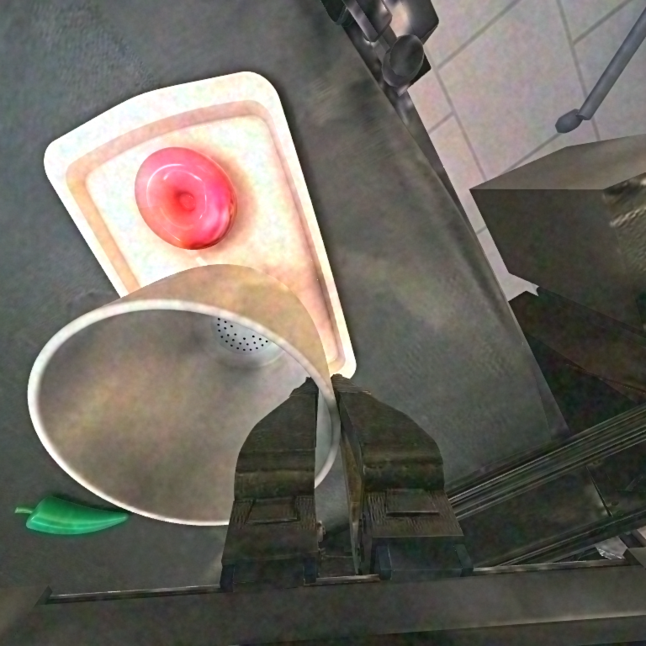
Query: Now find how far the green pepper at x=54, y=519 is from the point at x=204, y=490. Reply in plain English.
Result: From the point at x=204, y=490 to the green pepper at x=54, y=519 it is 27.2 centimeters.
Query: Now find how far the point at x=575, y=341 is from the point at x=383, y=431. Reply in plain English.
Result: From the point at x=383, y=431 to the point at x=575, y=341 it is 96.1 centimeters.
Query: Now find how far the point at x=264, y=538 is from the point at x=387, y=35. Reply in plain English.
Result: From the point at x=387, y=35 to the point at x=264, y=538 it is 20.2 centimeters.
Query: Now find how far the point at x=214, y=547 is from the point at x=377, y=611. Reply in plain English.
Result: From the point at x=377, y=611 to the point at x=214, y=547 it is 41.2 centimeters.
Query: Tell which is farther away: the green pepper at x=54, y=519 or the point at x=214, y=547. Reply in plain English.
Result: Of the pair the green pepper at x=54, y=519 and the point at x=214, y=547, the one farther out is the point at x=214, y=547.
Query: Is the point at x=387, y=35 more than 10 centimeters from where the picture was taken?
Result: Yep
